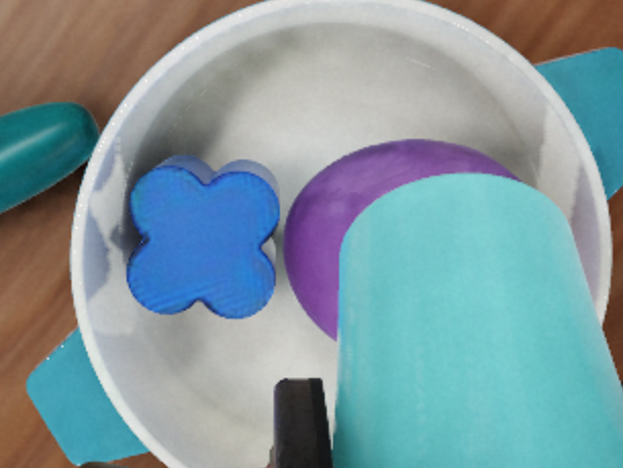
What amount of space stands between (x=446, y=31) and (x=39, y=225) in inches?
5.05

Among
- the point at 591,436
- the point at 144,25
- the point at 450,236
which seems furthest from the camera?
the point at 144,25

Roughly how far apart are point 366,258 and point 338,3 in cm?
8.9

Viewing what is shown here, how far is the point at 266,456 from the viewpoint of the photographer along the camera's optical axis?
279 millimetres

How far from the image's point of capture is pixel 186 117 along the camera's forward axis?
0.958 feet

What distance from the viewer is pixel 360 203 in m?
0.247

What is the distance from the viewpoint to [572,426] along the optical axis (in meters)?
0.133

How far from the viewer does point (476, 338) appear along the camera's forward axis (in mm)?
142

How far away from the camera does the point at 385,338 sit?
0.149 metres

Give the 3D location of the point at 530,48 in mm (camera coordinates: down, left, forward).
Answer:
(-52, -61, 295)

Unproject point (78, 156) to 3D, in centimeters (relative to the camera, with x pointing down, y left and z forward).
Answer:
(-2.1, 6.2, 27.8)

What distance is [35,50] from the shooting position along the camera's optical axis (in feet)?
0.956

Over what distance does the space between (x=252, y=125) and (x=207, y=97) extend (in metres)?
0.015

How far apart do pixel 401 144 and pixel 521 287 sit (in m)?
0.117

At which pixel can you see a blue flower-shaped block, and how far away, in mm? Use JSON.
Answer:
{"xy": [221, 260], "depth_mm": 259}

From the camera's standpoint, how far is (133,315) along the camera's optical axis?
11.28 inches

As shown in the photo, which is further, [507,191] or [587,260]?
[587,260]

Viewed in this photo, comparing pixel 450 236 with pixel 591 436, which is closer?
pixel 591 436
